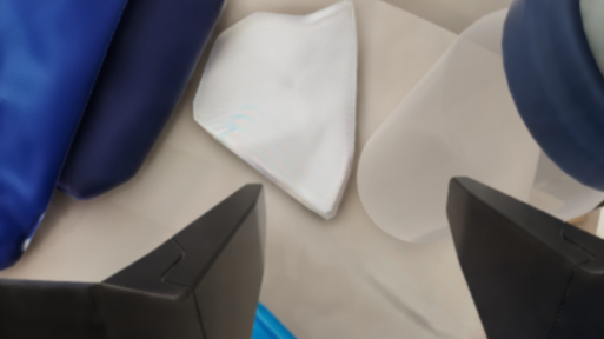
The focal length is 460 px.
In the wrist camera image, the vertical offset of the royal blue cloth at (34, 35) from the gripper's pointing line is 27 millimeters up.
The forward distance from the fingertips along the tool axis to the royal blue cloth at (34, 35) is 148 millimeters.
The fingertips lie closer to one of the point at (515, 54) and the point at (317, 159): the point at (515, 54).
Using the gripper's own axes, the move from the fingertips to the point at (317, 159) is 5 millimeters left, 62 millimeters down and 163 millimeters forward.
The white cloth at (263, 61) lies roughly 193 millimeters from the fingertips.
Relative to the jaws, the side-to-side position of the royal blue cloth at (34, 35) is 172 millimeters left.
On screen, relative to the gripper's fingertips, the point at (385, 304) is lower.
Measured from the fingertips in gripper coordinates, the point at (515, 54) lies 43 millimeters right, 34 millimeters up and 18 millimeters forward.
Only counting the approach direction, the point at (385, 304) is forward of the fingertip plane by 125 millimeters.
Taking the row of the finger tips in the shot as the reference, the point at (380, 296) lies below it.
